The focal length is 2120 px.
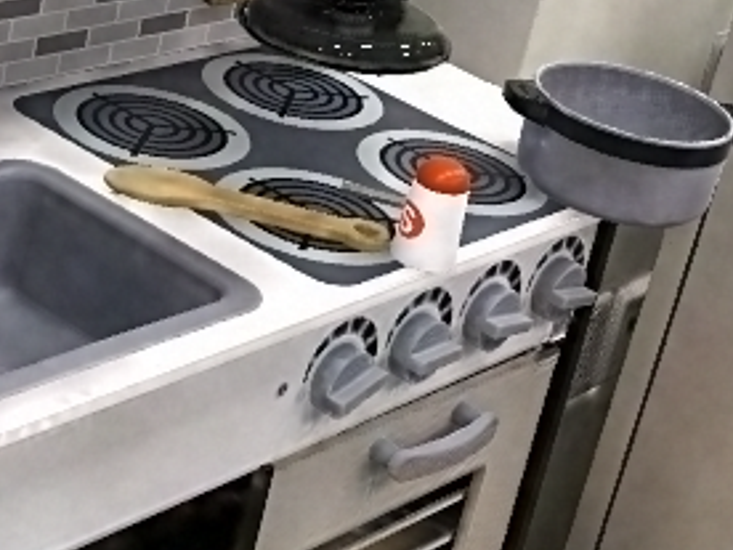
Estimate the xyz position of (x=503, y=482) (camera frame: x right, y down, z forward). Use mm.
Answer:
(87, 132, 1373)

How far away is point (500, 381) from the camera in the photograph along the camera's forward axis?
1.307 meters

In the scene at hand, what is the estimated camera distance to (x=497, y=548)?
55.59 inches

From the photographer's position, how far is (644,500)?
1801 millimetres

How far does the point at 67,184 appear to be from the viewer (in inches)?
44.55

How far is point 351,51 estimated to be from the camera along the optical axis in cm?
114.6

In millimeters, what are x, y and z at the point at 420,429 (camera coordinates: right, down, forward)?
(32, 90, 1252)

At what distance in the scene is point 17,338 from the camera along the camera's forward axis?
3.653 feet

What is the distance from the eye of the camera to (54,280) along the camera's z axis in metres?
1.136

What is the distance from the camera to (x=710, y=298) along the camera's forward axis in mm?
1719

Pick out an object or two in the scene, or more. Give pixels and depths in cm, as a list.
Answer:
- grey pot (598, 147): 123.1 cm
- black pot lid (293, 33): 115.2 cm
- wooden utensil (168, 184): 114.7 cm
- sink basin (25, 267): 114.8 cm
- white salt shaker (412, 240): 113.5 cm
- hob knob (553, 288): 127.5 cm
